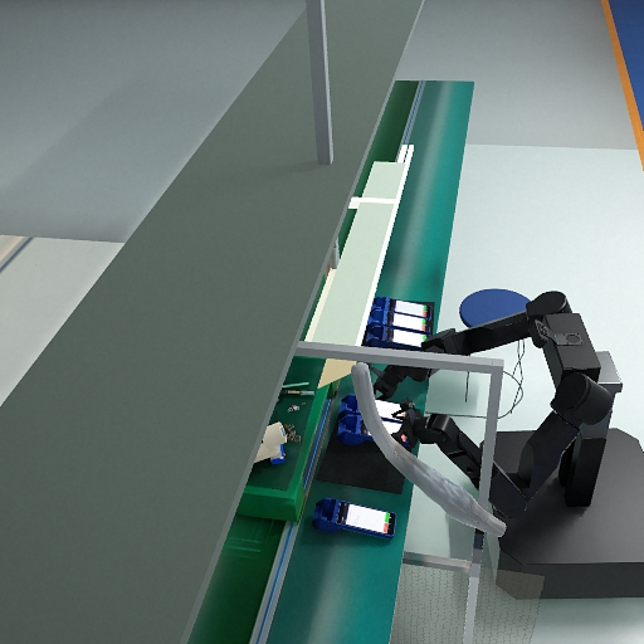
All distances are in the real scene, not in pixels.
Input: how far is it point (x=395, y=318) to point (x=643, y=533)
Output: 1.12 metres
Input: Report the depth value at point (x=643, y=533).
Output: Close to 2.56 metres.
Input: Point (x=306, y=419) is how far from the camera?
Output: I'd say 2.30 metres.
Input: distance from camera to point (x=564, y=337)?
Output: 2.29 metres, roughly.
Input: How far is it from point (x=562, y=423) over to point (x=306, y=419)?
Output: Roughly 0.75 metres.
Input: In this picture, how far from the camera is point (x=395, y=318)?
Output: 2.75 metres or so.
